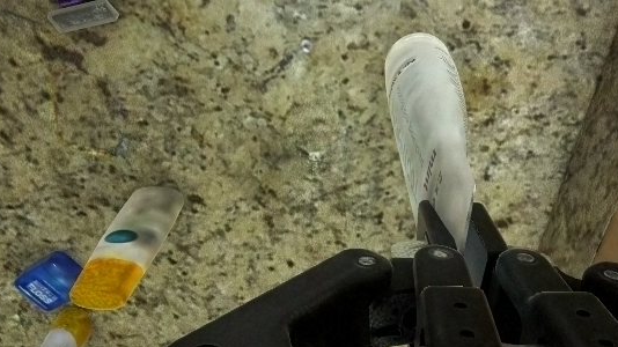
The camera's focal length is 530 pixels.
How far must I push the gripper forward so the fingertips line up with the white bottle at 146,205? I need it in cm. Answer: About 20 centimetres along the axis.
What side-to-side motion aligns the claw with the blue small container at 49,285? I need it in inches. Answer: 11 inches left, more or less.
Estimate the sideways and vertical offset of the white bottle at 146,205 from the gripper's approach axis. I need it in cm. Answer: Move the gripper 18 centimetres left and 7 centimetres down.
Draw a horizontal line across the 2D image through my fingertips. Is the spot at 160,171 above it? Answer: Yes.
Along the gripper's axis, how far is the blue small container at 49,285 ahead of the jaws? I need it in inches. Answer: Something like 9 inches.
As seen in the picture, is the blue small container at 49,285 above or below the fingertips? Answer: The blue small container at 49,285 appears below the fingertips in the picture.
